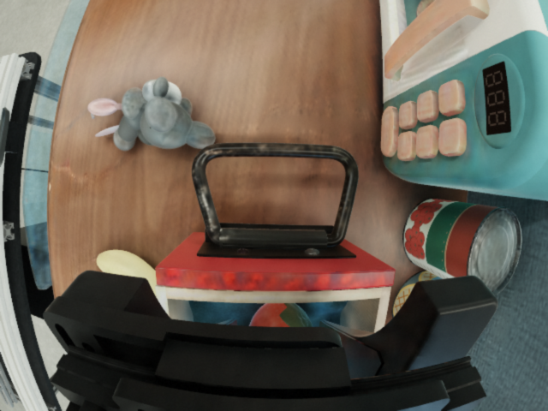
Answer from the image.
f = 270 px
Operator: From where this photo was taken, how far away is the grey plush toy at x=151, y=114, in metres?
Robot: 0.14 m or so.
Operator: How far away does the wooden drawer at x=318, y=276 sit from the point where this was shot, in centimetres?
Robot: I'd say 12 cm.
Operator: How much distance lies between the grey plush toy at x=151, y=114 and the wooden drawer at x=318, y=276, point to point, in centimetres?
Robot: Looks like 13 cm.
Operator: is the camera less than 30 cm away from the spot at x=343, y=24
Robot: yep
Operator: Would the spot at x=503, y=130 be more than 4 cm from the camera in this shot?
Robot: yep
